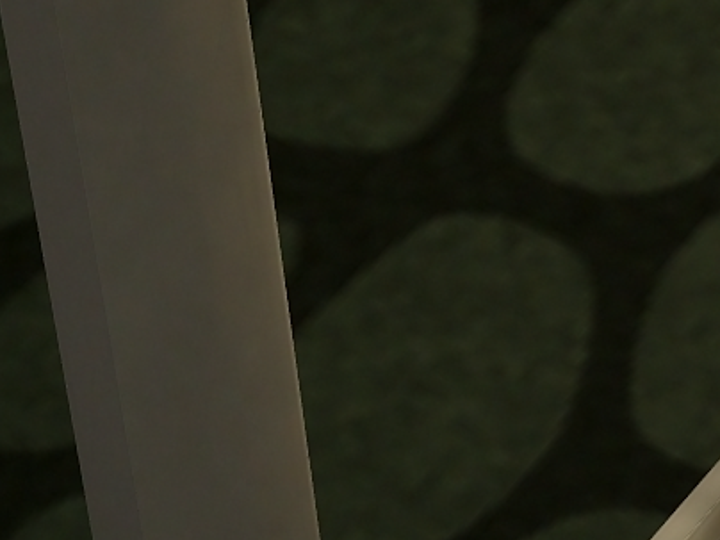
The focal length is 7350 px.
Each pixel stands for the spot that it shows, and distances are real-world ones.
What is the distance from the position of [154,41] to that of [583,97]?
5.361ft

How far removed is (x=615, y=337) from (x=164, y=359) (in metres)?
1.382

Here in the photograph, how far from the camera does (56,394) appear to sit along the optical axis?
453.1 cm

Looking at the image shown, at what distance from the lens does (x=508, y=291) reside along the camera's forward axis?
4554mm

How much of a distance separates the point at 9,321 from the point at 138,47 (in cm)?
155.9

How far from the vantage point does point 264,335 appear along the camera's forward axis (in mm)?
3234

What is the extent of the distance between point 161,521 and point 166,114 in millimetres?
235

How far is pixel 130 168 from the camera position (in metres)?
3.062

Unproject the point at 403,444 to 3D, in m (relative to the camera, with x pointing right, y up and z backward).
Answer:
(0.027, -0.107, -4.483)

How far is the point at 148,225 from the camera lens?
10.163ft

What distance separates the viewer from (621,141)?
15.171 ft

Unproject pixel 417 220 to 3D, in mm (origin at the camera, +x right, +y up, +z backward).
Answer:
(36, 31, -4597)

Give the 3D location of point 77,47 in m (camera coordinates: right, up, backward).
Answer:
(-0.114, 0.090, -2.979)

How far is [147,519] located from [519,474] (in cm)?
126.1

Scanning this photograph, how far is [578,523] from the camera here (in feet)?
14.546

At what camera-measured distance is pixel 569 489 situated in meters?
4.451

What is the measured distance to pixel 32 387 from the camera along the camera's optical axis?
4536 millimetres
